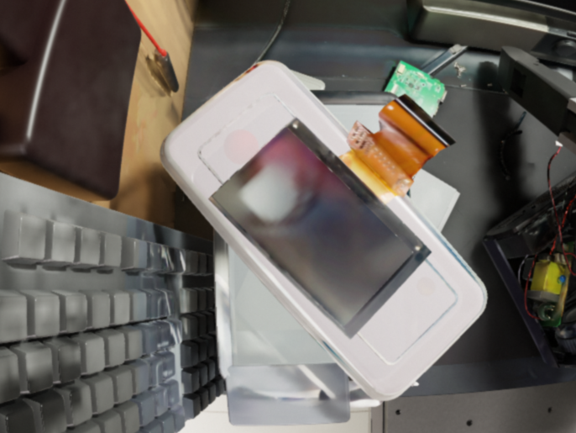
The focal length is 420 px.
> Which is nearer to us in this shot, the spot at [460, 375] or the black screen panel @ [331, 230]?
The black screen panel @ [331, 230]
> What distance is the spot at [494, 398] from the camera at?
0.691 m
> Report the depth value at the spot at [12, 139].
0.132 m
